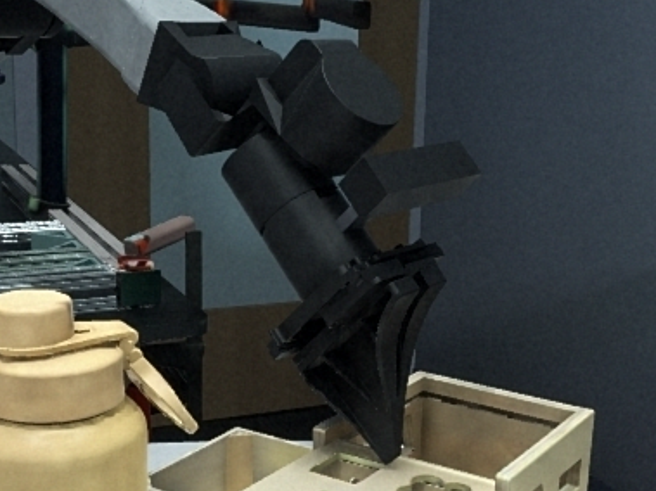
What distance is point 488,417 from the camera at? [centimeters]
81.9cm.

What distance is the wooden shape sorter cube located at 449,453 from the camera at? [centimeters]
84.3cm.

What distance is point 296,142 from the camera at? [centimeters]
68.2cm.

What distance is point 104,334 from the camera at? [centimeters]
59.0cm.

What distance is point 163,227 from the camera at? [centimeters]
119.8cm.

